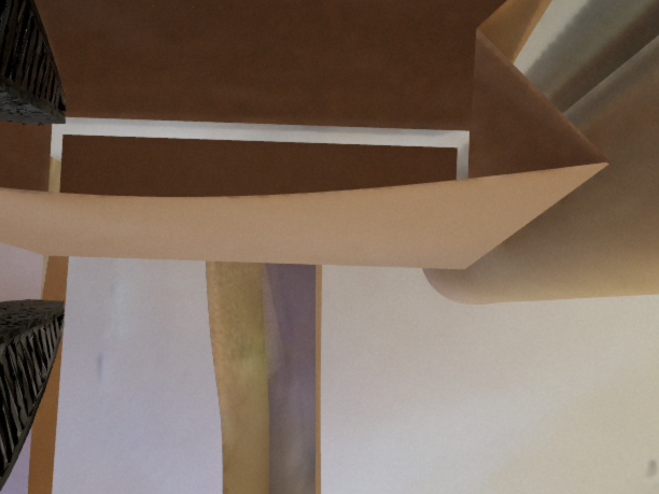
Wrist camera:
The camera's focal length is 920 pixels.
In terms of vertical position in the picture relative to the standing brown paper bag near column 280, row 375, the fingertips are further up.
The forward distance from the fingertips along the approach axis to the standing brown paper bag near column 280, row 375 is 0.373 meters.
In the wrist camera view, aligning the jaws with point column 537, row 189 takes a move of 0.105 meters right and 0.006 meters up.
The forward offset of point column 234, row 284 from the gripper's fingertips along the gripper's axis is 0.365 meters.
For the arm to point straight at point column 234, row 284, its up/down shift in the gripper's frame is 0.044 meters down.
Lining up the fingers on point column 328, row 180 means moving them 0.016 meters right and 0.017 meters up.
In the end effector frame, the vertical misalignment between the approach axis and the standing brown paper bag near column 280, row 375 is 0.101 meters down.
